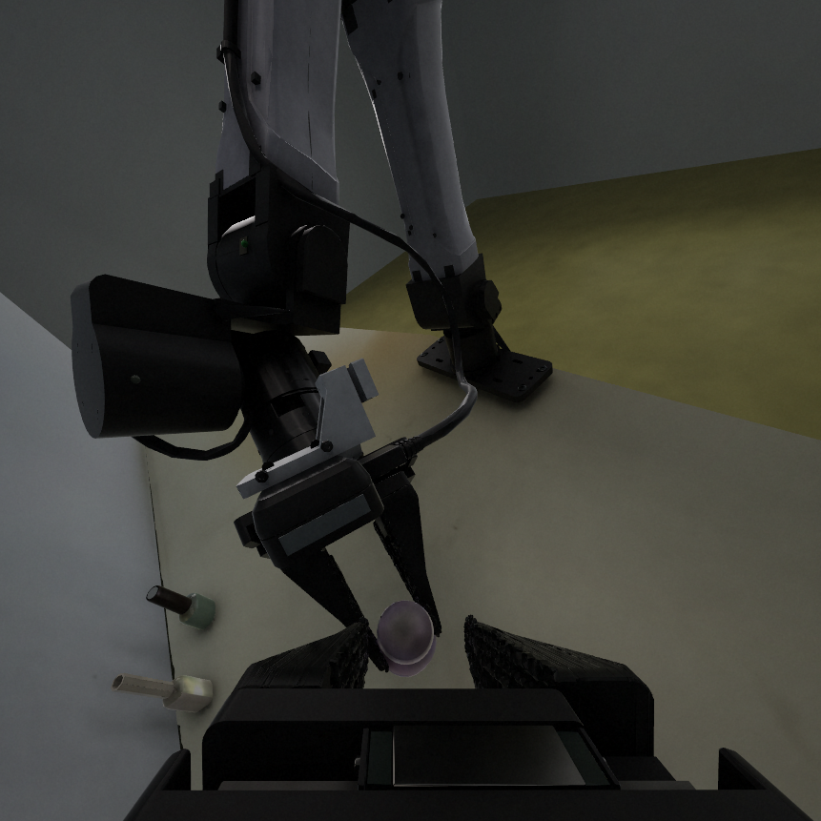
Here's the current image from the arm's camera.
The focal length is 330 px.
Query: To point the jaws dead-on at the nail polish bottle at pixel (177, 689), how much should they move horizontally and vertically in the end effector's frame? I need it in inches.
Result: 7.9 inches to the left, then 5.3 inches down
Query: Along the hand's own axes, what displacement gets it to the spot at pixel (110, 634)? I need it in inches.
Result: 11.4 inches to the left, then 4.1 inches down, then 7.1 inches forward
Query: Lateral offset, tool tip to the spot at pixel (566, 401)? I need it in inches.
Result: 7.6 inches to the right
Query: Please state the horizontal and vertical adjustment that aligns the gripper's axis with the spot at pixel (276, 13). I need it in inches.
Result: 2.7 inches to the left, then 11.8 inches up
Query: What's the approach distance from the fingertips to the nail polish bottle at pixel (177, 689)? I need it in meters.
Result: 0.146 meters
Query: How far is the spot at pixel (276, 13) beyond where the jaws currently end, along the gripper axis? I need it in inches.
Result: 1.0 inches
